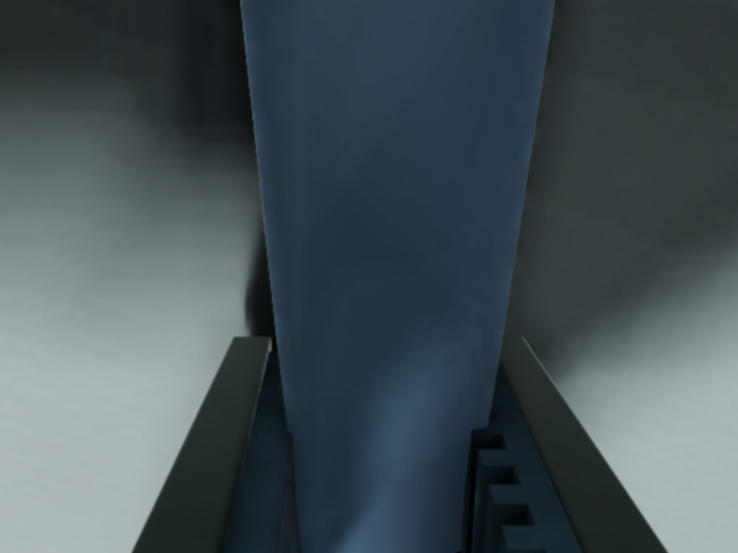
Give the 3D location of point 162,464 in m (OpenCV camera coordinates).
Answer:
(-0.024, 0.022, 0.087)

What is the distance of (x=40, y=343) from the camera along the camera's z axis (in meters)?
0.074

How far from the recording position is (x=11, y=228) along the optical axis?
0.065 m

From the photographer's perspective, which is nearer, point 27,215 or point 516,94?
point 516,94

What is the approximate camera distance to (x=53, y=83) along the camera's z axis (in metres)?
0.057

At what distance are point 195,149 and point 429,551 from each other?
0.038 meters

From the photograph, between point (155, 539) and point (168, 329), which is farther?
point (168, 329)

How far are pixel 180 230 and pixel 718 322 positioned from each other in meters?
0.053

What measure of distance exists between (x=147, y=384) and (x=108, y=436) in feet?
0.034

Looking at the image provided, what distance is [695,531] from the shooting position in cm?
9.9

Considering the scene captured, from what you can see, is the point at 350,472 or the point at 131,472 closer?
the point at 350,472

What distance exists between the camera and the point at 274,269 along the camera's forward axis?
4.7cm

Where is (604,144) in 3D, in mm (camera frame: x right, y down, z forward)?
(19, -11, 62)

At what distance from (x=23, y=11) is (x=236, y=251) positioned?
0.026 m

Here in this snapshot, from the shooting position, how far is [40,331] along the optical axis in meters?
0.073

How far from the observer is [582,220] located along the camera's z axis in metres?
0.067

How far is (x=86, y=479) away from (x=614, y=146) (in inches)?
2.72

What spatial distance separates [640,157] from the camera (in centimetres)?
6.3

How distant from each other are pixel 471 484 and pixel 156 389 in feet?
0.127

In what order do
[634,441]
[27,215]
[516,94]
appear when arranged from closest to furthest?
[516,94] → [27,215] → [634,441]

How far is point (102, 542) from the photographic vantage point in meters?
0.097

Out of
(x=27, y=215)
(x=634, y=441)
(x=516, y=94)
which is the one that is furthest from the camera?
(x=634, y=441)

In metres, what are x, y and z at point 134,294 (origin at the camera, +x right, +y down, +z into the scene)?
(-0.022, 0.002, 0.070)
